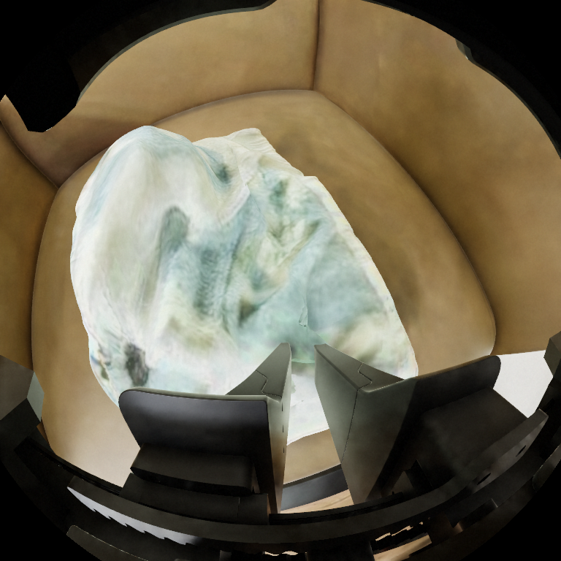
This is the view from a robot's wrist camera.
distance camera to point x=244, y=59:
23.6 cm
point x=52, y=183–point x=250, y=234 distance:
48.8 cm
extra camera distance point x=143, y=86 compared to point x=250, y=234:
7.8 cm
point x=318, y=226 depth from viewpoint:
13.0 cm
camera range to point x=52, y=183:
26.6 cm
